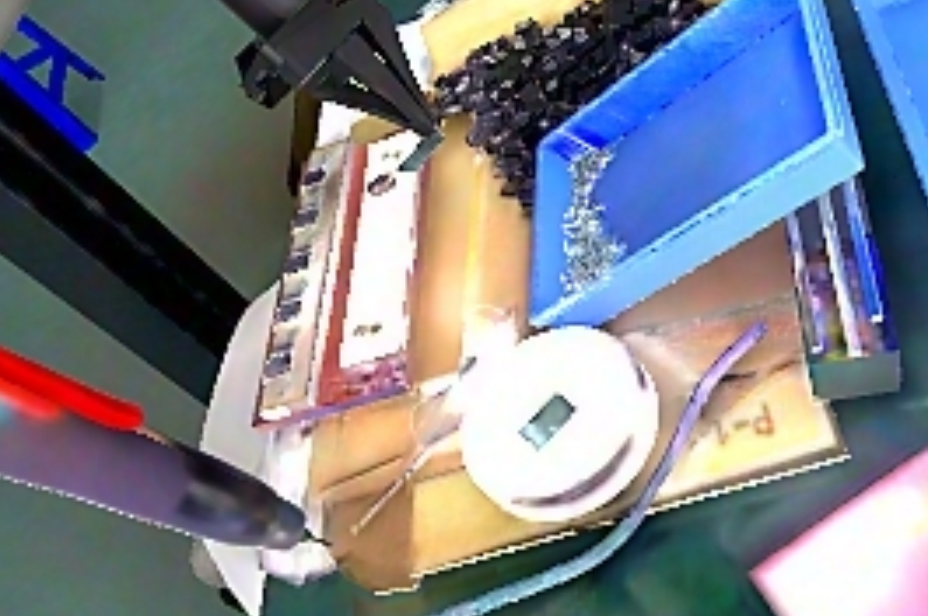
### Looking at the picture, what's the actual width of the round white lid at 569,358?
108 mm

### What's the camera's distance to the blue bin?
577 mm

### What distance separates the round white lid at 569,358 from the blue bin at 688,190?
122 mm

